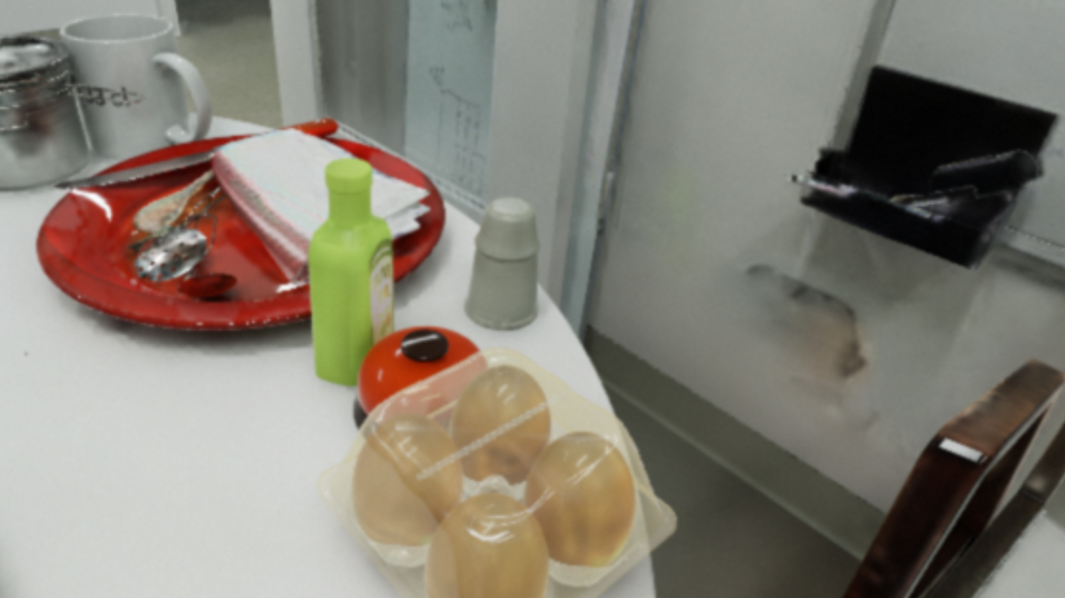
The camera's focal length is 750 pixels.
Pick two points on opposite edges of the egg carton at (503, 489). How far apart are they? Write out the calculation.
Physical span ≈ 9.9 cm
Opposite edges: (390, 582), (602, 409)
Span in the image = √((602 − 390)² + (582 − 409)²) = 274 px
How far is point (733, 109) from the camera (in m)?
1.11
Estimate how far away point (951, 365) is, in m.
1.00
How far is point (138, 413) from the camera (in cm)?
37.2
